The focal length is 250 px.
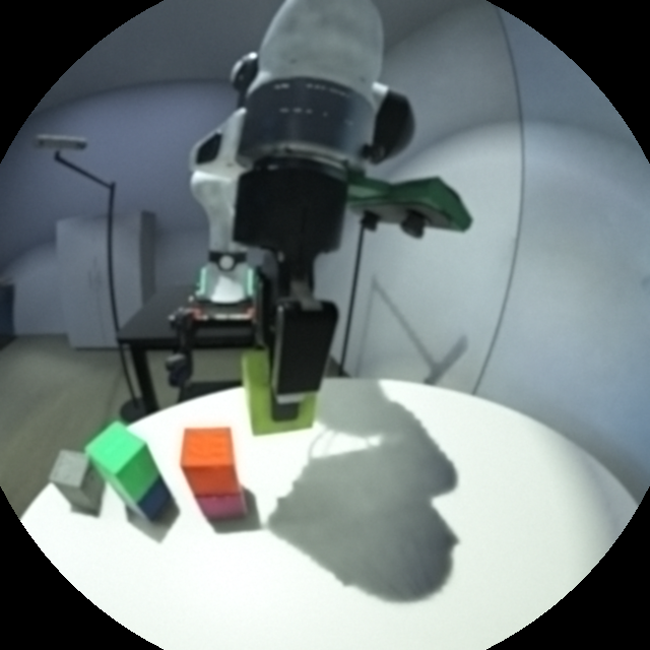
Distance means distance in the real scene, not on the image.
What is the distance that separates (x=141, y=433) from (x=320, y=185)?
1.356 feet

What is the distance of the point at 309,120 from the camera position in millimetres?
96

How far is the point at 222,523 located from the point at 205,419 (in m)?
0.19

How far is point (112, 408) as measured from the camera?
1.09 meters

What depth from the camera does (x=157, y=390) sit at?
138.2 centimetres

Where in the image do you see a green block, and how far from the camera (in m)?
[123, 470], 0.143 m

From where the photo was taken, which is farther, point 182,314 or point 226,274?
point 226,274

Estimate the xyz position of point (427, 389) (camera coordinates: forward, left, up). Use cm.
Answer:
(52.9, -23.5, -14.8)

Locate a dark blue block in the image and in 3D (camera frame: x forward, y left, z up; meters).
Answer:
[164, 493], at (0.199, 0.185, -0.193)

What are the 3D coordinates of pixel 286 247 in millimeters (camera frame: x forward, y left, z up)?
(128, 20, 41)

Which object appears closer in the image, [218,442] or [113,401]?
[218,442]

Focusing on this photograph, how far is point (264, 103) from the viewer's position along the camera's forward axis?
9.4 cm

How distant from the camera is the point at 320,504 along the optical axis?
0.823 feet

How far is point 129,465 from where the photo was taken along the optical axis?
0.499ft

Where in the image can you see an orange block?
[202, 467]

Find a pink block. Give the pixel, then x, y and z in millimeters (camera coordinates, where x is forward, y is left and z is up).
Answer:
(215, 509), at (201, 118, -200)

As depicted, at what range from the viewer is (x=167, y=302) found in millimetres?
763

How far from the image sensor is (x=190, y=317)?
1.729ft

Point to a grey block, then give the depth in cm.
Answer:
[95, 482], 16.6 cm

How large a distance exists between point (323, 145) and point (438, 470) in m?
0.41

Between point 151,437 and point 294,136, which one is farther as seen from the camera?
point 151,437

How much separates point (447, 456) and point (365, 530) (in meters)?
0.19
